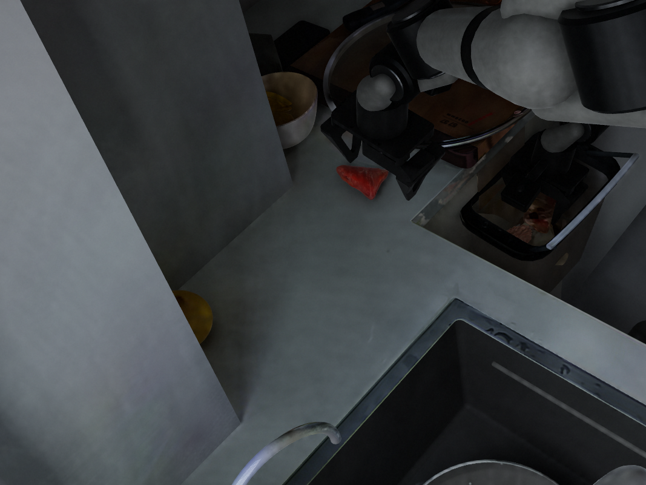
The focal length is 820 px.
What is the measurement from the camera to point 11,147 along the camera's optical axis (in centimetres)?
58.0

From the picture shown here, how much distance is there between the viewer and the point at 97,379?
0.746 metres

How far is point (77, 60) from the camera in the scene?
0.844 meters

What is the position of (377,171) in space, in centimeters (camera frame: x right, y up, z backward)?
(7.8, 10.1, -116.3)

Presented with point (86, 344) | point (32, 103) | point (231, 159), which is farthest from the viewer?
point (231, 159)

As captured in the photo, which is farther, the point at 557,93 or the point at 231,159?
the point at 231,159

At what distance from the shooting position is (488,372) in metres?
1.037

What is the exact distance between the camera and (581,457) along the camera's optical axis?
1012mm

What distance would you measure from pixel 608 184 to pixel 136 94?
2.234 feet

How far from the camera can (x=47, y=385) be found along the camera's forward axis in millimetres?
704

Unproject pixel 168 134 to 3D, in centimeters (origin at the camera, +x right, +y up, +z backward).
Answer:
(-18.5, 12.9, -98.0)

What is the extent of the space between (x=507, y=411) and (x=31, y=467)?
1.996ft

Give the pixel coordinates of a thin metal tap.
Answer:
(334, 438)

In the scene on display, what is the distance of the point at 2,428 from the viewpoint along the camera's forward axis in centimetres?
68.8

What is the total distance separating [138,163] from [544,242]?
671 mm

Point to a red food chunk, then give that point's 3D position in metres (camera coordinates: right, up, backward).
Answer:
(370,183), at (0.067, 0.082, -1.145)

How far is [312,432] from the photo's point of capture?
2.119 ft

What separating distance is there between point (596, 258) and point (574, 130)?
83.2cm

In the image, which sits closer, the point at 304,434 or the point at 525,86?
the point at 525,86
